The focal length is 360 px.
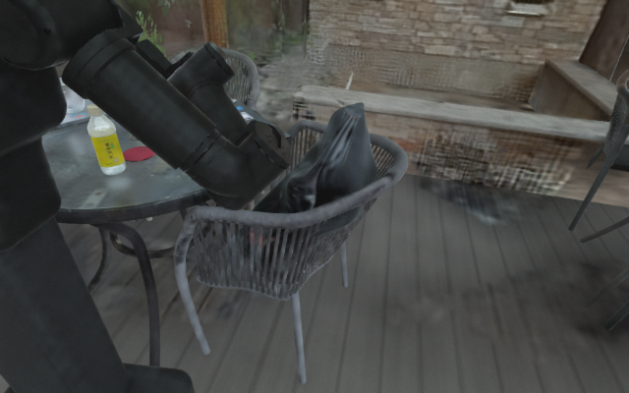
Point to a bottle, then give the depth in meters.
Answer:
(109, 147), 0.852 meters

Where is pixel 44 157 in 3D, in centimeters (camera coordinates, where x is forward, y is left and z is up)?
(57.3, 43.4, 6.2)

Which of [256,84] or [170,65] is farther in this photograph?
[256,84]

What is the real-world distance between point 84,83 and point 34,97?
0.128m

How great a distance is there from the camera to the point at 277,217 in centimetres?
80.1

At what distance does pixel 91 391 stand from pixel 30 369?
13.8 cm

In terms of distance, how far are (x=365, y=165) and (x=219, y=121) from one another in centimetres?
41.2

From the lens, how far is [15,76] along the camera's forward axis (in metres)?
0.452

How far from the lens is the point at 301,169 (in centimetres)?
93.6

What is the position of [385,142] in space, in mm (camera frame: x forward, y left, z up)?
(1059, -212, 159)

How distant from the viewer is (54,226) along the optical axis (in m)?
0.640

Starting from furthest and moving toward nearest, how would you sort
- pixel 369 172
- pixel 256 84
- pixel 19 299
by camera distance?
pixel 256 84 → pixel 369 172 → pixel 19 299

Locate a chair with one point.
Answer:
(242, 277)

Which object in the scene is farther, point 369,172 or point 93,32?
point 369,172

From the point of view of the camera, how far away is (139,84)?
1.419 feet

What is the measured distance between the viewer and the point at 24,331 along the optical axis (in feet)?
2.077

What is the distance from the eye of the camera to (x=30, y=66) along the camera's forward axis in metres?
0.400

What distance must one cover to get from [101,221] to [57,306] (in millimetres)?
191

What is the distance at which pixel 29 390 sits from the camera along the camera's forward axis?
764mm
